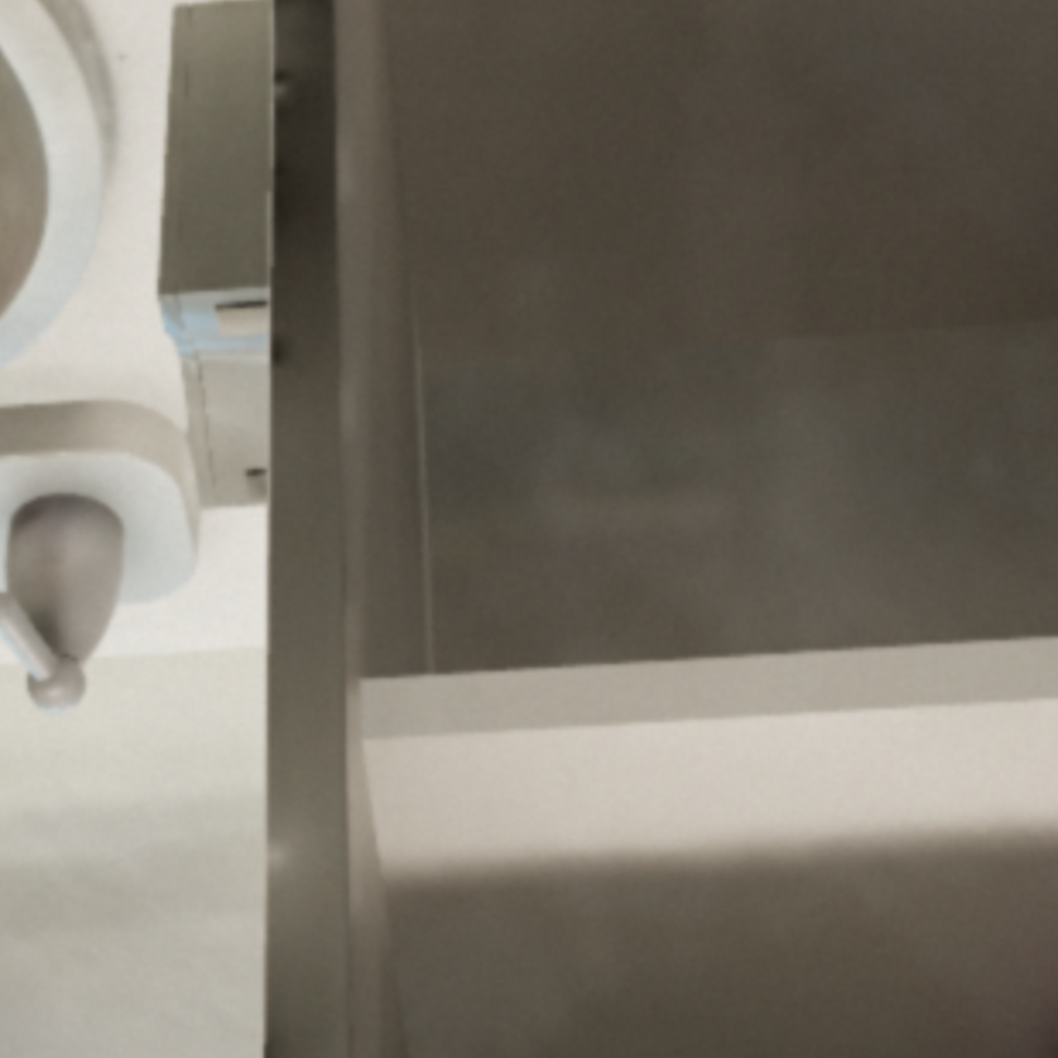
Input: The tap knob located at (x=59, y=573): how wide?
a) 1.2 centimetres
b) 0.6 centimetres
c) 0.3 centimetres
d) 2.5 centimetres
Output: d
